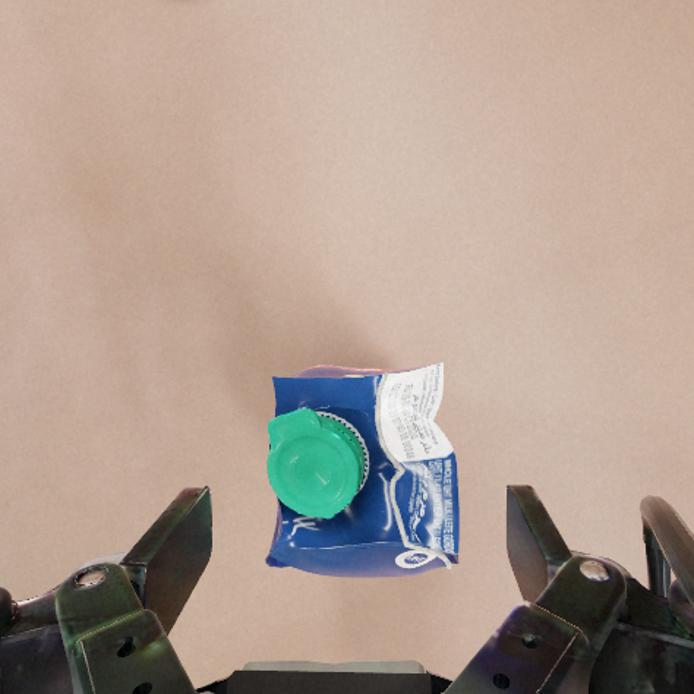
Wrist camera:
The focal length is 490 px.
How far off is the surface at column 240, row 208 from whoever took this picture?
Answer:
39.7 centimeters
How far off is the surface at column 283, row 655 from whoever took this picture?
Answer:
36.6 centimeters
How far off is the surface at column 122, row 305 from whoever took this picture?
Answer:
40.0 centimeters
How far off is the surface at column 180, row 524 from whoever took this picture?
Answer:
13.2 centimeters
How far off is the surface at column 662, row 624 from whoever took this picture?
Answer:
9.2 centimeters
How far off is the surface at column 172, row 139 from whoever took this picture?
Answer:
40.8 centimeters
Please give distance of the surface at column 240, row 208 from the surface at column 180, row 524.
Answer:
31.1 centimeters
